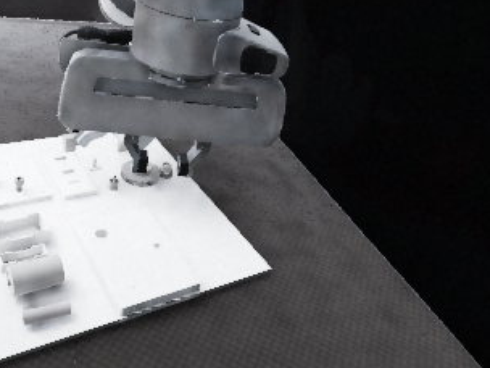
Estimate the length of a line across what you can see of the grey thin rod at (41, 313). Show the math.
Actual size ≈ 5.0 cm
Endpoints: (22, 318), (70, 307)
Size in pixels = sqrt((70 - 22)^2 + (318 - 307)^2) = 49 px
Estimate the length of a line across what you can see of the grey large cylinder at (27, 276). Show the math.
Actual size ≈ 6.2 cm
Endpoints: (6, 282), (62, 267)
Size in pixels = sqrt((62 - 6)^2 + (282 - 267)^2) = 58 px
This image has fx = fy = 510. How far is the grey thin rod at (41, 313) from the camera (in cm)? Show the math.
Depth = focal length * actual size / size in pixels = 510 * 5.0 / 49 = 52.0 cm
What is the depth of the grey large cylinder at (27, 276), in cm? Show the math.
Depth = focal length * actual size / size in pixels = 510 * 6.2 / 58 = 54.5 cm
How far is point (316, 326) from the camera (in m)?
0.609
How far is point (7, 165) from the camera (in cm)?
76.5
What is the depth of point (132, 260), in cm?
62.7
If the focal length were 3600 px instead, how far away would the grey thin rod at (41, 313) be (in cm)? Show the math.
Depth = focal length * actual size / size in pixels = 3600 * 5.0 / 49 = 367.3 cm
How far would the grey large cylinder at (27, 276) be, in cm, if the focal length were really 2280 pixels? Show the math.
Depth = focal length * actual size / size in pixels = 2280 * 6.2 / 58 = 243.7 cm
